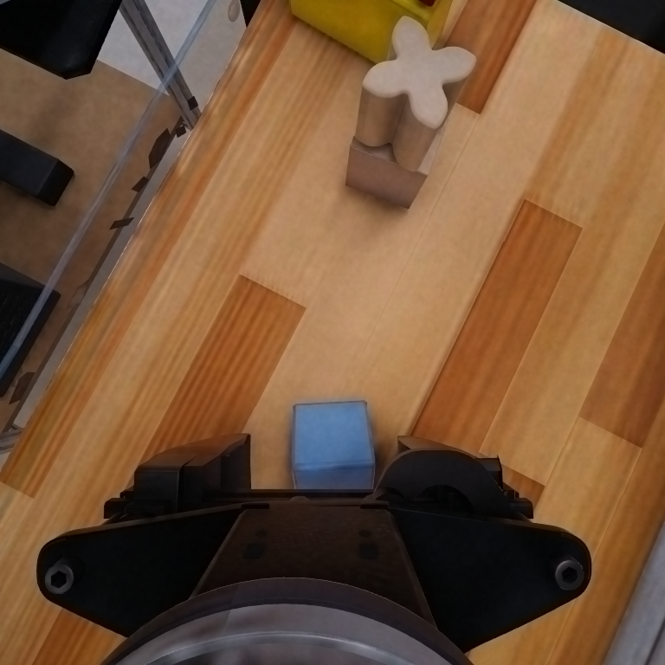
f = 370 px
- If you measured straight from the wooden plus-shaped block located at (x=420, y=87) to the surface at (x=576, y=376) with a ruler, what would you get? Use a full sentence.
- Measured in 3D, the distance from the wooden plus-shaped block located at (x=420, y=87) to the surface at (x=576, y=376) is 126 millimetres.
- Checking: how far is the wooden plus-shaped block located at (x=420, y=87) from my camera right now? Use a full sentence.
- Seen from the camera, the wooden plus-shaped block located at (x=420, y=87) lies at a depth of 100 millimetres.
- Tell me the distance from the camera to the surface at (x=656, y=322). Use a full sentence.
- The estimated depth of the surface at (x=656, y=322) from the camera is 156 millimetres.
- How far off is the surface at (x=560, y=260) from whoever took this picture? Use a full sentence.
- In camera coordinates, the surface at (x=560, y=260) has a depth of 156 millimetres.
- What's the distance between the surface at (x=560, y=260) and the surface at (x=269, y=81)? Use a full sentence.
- As the crow flies, the surface at (x=560, y=260) to the surface at (x=269, y=81) is 145 millimetres.
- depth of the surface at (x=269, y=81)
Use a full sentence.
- Along the camera's viewing axis, the surface at (x=269, y=81) is 159 millimetres out.
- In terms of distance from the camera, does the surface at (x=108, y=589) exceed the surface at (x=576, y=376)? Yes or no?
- No.
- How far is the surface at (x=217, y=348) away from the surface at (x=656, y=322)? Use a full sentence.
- Measured in 3D, the distance from the surface at (x=217, y=348) to the surface at (x=656, y=322) is 182 millimetres.
